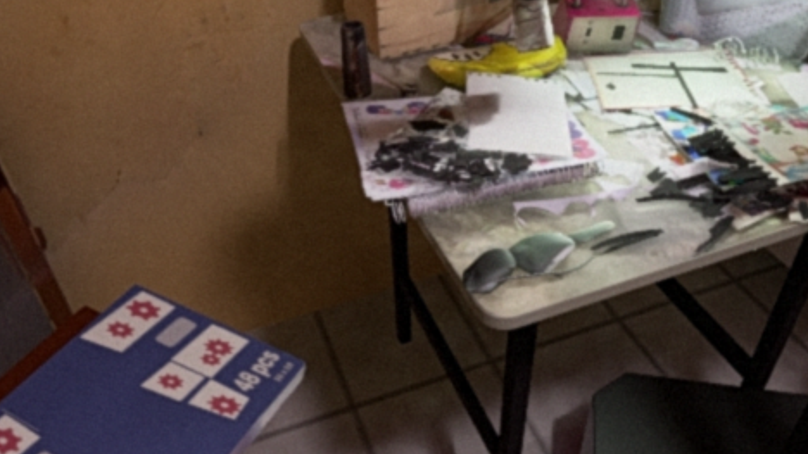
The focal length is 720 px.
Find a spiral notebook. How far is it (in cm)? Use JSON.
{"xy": [537, 180], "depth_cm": 90.8}
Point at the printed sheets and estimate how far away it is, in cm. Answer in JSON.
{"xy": [385, 121], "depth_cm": 100.5}
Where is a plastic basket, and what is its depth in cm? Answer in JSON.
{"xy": [798, 11], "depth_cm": 106.7}
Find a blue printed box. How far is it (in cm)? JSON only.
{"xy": [135, 423], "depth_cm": 79.5}
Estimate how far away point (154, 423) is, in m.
0.793
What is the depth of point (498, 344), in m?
1.748
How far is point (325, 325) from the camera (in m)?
1.827
